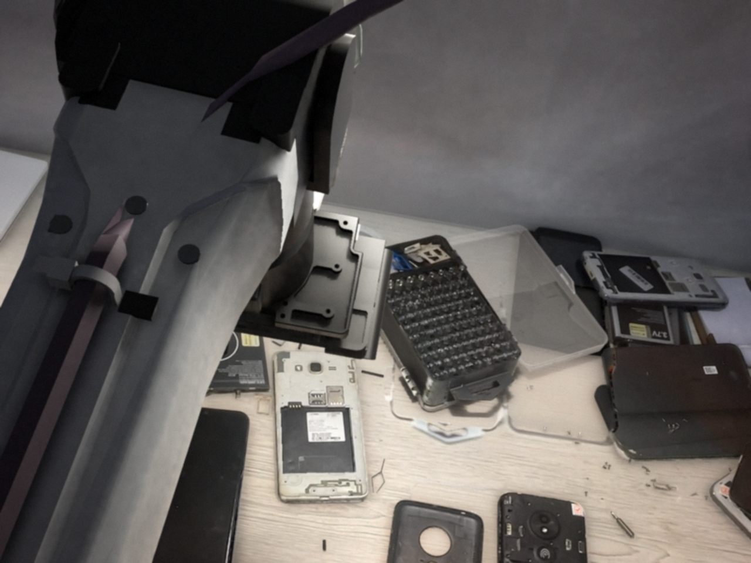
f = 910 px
[INFO] true width of the phone component at pixel (x=628, y=321) (inches): 2.4
